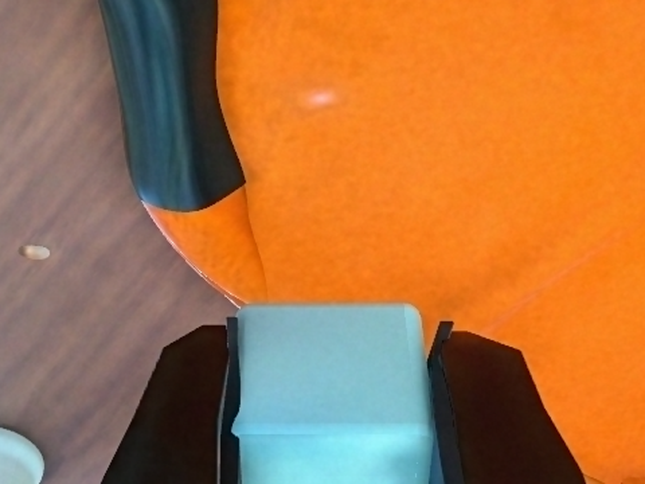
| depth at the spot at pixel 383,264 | 23.0 cm. |
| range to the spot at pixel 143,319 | 24.3 cm. |
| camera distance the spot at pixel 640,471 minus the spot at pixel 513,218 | 5.8 cm. |
